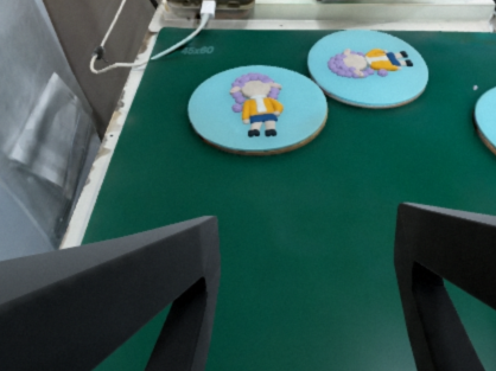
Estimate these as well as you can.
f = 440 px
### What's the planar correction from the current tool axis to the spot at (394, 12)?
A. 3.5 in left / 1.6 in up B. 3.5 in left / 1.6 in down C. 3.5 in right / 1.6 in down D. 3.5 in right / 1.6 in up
D. 3.5 in right / 1.6 in up

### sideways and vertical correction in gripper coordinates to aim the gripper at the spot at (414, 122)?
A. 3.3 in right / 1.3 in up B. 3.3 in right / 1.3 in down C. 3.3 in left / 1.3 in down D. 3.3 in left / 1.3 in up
B. 3.3 in right / 1.3 in down

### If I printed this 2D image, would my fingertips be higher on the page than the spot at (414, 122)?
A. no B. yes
A. no

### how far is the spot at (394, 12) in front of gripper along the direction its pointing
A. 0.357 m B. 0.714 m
A. 0.357 m

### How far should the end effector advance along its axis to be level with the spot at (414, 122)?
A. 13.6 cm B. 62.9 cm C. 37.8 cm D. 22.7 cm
D. 22.7 cm

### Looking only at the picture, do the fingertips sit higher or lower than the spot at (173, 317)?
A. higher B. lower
A. higher

